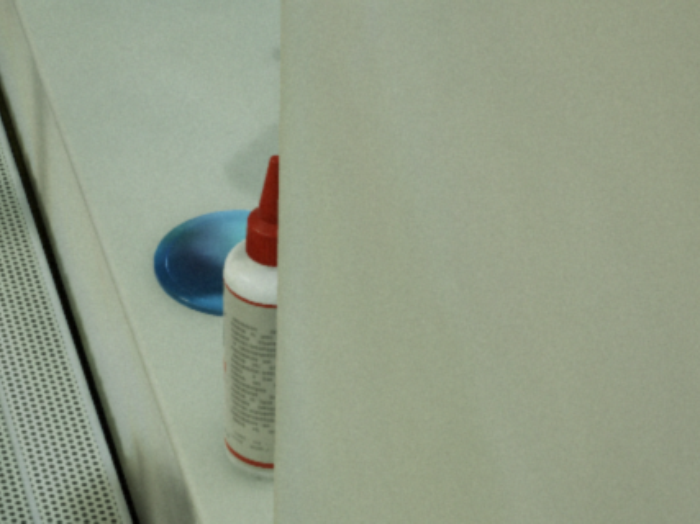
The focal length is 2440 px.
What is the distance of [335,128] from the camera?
769mm

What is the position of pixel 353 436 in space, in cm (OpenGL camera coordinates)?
(0.1, -5.8, -80.7)

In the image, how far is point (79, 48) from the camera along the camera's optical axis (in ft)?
4.229

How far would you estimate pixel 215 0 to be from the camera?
1332mm

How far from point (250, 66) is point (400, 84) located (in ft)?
1.959

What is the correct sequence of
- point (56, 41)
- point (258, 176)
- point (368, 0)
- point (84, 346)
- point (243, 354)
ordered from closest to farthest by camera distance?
1. point (368, 0)
2. point (243, 354)
3. point (258, 176)
4. point (56, 41)
5. point (84, 346)

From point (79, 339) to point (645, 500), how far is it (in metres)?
0.851

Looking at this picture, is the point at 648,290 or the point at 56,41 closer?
the point at 648,290

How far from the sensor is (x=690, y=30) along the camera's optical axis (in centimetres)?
48.0

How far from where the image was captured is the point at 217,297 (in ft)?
3.662

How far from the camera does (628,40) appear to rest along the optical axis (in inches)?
20.21

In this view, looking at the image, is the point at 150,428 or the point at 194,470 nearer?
the point at 194,470

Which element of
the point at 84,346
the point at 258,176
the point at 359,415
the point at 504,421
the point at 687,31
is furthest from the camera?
the point at 84,346

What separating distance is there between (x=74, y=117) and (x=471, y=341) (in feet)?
2.001

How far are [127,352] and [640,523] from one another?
713mm

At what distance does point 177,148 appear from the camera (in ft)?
3.991

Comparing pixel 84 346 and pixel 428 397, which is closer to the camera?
pixel 428 397

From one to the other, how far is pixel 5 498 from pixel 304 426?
41.8 cm

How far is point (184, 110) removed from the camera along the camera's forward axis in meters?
1.244

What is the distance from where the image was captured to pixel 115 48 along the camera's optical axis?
129.0 cm

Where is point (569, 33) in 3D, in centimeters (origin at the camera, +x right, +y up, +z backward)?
(4.9, 5.1, -54.8)

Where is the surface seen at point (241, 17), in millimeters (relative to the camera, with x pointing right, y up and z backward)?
(-59, 133, -1319)

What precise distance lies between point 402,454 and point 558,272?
0.181m
